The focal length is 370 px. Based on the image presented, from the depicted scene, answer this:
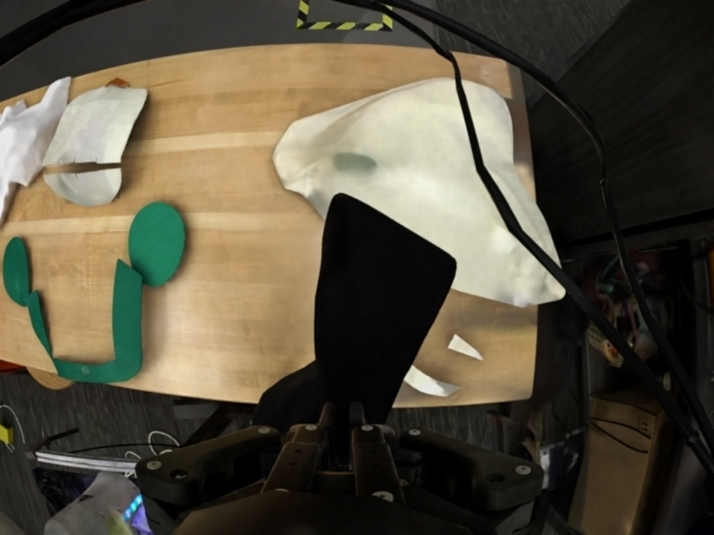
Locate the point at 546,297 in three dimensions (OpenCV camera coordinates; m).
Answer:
(0.265, 0.042, 0.465)

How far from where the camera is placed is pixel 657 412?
0.570 metres

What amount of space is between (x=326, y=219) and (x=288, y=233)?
0.314m

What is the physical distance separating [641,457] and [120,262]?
1084 mm

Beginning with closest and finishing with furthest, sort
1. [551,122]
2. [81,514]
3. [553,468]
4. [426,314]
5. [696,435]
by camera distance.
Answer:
[696,435], [426,314], [81,514], [551,122], [553,468]

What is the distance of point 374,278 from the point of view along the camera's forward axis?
238 mm

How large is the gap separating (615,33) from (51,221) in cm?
113.1

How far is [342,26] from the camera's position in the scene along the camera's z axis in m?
1.613

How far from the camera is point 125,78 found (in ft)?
1.755

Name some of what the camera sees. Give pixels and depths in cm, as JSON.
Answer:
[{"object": "green felt strap", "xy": [155, 238], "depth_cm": 50.3}]

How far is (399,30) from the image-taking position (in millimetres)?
1630

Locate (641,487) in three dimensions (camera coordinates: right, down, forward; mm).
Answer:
(630, 487, 532)

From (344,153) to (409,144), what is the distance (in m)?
0.093

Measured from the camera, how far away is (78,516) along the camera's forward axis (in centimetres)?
41.0

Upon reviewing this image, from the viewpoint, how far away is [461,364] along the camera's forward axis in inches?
20.93

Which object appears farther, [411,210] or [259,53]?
[259,53]

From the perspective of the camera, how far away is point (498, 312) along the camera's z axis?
53.7 cm

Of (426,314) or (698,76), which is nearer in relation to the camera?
(426,314)
